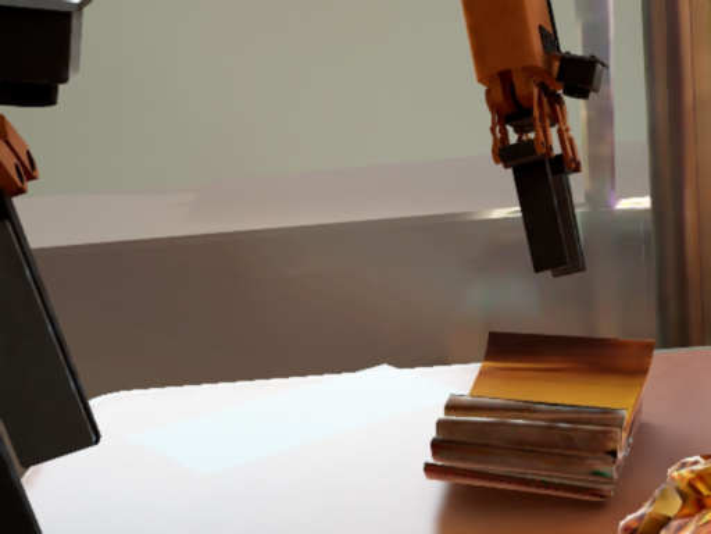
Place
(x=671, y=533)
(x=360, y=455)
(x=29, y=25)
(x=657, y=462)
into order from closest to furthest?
(x=29, y=25)
(x=671, y=533)
(x=657, y=462)
(x=360, y=455)

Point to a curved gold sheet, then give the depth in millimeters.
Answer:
(615, 381), 979 millimeters

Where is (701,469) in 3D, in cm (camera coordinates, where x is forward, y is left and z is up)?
(72.7, -15.7, -9.2)

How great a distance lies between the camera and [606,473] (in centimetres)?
89.2

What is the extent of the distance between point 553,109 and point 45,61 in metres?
0.713

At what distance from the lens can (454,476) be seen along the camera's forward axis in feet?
2.948

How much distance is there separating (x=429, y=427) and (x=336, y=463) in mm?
81

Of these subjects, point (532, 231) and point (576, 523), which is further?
point (532, 231)

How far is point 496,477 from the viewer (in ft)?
2.932

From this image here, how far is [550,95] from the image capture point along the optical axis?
102.5 centimetres

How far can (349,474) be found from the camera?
3.204 feet

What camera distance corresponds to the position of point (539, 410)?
909 millimetres

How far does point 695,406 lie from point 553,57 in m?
0.244

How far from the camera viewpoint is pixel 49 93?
35.1 cm

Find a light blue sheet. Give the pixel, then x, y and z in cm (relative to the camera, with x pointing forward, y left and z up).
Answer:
(277,422), at (108.2, 5.3, -10.5)

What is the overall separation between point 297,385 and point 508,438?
0.966ft

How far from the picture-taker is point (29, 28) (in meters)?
0.340

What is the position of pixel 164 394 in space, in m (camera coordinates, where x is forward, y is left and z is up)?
(1.179, 0.141, -0.094)

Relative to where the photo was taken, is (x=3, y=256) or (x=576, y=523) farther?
(x=576, y=523)
